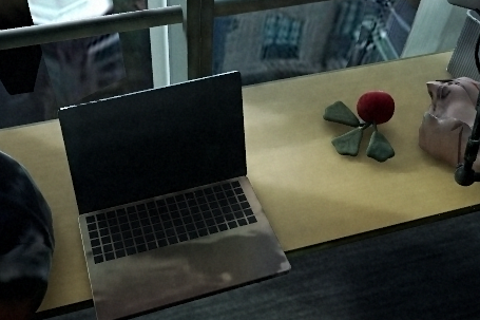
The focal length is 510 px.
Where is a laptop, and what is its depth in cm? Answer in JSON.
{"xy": [136, 213], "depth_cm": 95.0}
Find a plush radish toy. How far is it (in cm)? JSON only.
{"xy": [371, 107], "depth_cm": 107.6}
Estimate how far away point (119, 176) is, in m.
0.952
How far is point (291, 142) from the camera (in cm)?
109.9
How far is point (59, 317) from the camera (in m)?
1.621
